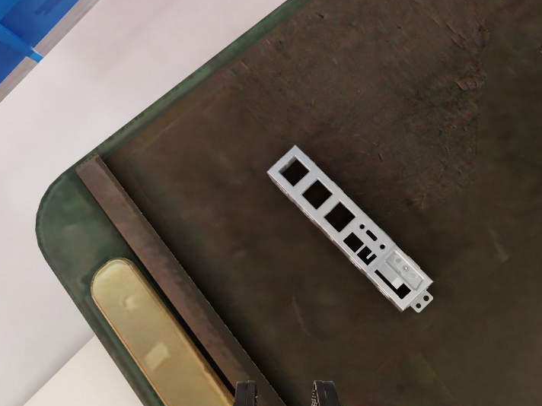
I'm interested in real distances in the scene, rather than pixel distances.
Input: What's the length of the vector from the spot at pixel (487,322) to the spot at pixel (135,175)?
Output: 259 mm
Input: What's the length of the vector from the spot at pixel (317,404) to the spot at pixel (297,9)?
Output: 387 mm
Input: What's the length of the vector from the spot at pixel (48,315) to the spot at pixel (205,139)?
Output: 231 mm
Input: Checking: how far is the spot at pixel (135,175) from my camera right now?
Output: 480 mm
